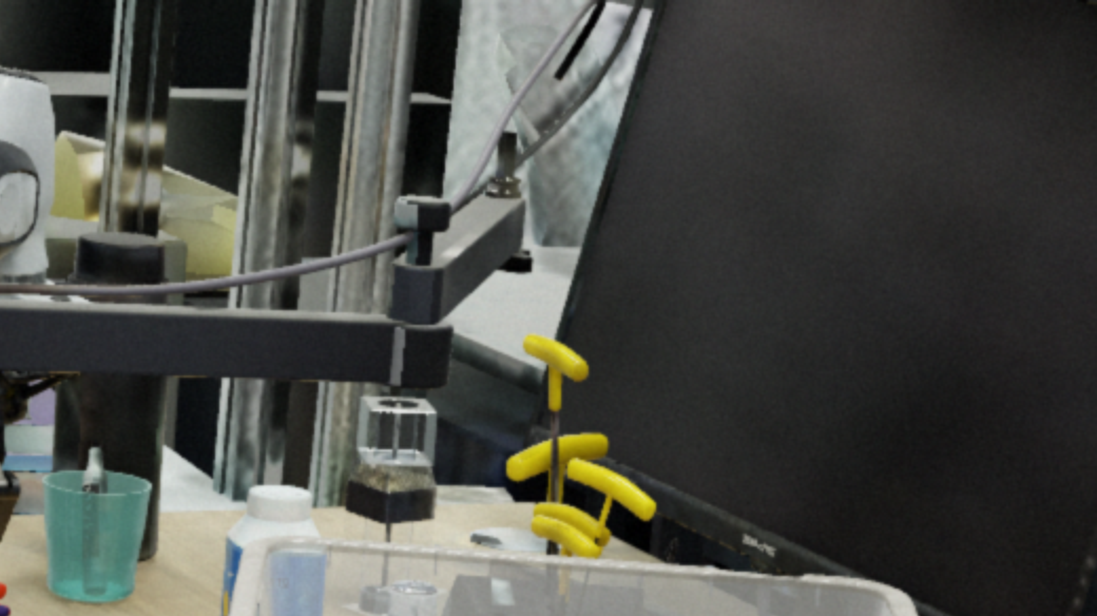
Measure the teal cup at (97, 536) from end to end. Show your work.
True size ≈ 8.0 cm
Opposite edges: (97, 493), (97, 602)
Apparent size = 602 - 493 = 109 px
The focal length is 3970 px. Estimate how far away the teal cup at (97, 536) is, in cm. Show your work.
Depth = focal length × true size / apparent size = 3970 × 8.0 / 109 = 291.4 cm
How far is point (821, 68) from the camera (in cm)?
278.6
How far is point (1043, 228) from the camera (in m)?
2.519
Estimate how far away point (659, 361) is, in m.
2.905
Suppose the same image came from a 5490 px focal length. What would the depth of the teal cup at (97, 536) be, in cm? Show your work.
Depth = focal length × true size / apparent size = 5490 × 8.0 / 109 = 402.9 cm
